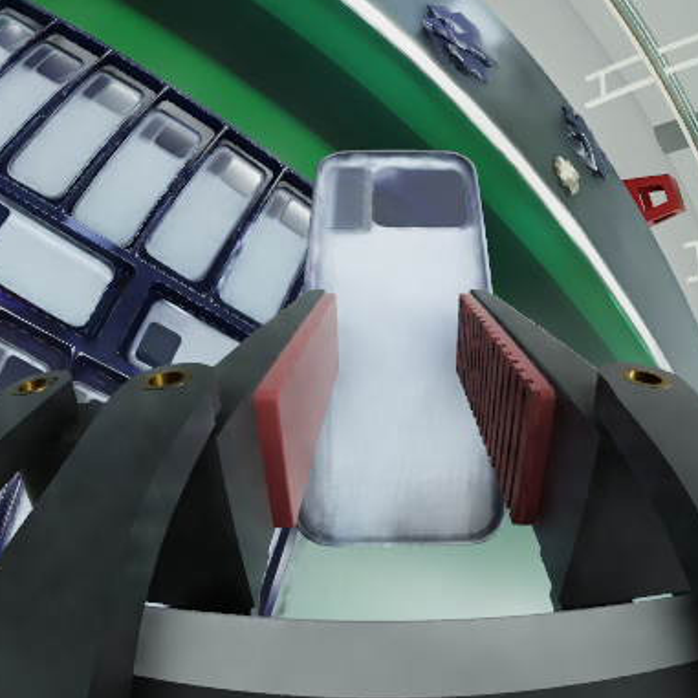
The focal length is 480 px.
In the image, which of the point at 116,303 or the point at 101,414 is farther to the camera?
the point at 116,303

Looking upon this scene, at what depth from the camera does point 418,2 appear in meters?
0.708

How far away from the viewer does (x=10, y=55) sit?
276 millimetres

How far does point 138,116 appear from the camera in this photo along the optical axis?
34.0cm

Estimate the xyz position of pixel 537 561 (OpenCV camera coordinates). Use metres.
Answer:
(0.273, 0.305, 0.604)

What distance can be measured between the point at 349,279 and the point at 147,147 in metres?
0.307

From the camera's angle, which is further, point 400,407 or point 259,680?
point 400,407

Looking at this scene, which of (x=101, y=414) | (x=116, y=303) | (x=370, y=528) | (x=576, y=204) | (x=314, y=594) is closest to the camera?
(x=101, y=414)

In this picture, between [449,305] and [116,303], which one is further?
[116,303]

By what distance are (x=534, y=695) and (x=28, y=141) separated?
41.6cm

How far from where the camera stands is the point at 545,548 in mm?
55

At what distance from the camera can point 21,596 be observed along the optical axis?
1.8 centimetres

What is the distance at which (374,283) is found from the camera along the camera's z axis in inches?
5.64

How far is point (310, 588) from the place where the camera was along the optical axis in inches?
15.65

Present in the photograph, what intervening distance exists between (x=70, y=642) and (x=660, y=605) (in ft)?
0.103

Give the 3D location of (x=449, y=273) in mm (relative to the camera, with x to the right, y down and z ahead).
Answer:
(30, -23, 143)

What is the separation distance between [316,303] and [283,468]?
5.5 cm

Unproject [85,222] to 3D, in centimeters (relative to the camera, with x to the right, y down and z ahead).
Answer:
(-19.7, -10.0, 31.5)

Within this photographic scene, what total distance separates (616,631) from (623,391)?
1.05 inches

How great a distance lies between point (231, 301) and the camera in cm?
37.4

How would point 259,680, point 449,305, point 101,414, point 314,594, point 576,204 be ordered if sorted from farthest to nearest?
point 576,204 > point 314,594 > point 449,305 > point 101,414 > point 259,680

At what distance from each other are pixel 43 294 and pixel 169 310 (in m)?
0.096

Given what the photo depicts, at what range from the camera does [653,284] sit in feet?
3.729
